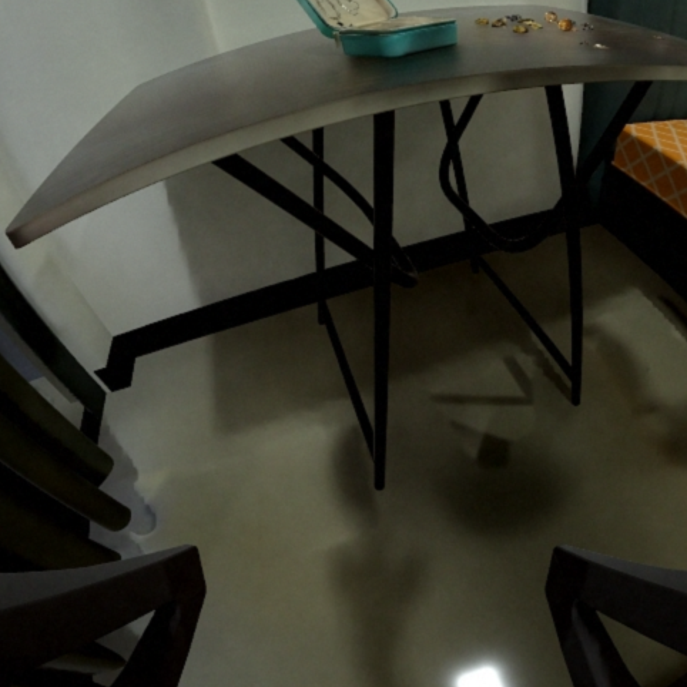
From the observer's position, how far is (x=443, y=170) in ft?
2.58

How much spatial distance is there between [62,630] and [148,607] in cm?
2.4

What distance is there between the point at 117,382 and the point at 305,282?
0.64 meters

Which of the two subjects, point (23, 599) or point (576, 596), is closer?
point (23, 599)

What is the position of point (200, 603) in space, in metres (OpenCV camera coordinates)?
(-0.034, 0.061, 0.081)

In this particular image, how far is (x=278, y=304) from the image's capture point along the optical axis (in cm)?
120.3

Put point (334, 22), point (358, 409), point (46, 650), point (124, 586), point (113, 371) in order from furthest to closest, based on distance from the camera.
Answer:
1. point (113, 371)
2. point (358, 409)
3. point (334, 22)
4. point (124, 586)
5. point (46, 650)

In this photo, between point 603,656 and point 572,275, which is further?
point 572,275

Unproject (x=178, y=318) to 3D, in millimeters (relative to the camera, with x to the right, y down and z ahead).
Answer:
(-483, -67, 1161)

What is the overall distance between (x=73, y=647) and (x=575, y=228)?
25.10 inches

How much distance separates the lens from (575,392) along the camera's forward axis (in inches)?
31.43

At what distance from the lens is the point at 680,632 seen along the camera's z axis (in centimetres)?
3.4

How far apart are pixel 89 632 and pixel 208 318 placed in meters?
1.20

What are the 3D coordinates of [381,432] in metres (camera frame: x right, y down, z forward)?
(0.062, 0.150, 0.690)

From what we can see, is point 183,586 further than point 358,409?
No

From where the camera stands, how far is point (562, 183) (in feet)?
1.56

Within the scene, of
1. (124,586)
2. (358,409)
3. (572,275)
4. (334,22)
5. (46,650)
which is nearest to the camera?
(46,650)

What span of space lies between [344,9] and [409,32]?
13.8 cm

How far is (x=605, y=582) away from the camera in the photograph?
0.06 m

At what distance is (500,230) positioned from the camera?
1168 mm

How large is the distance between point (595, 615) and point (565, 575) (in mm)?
12

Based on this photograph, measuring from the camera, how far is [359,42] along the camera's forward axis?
327 millimetres

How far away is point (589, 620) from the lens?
62mm
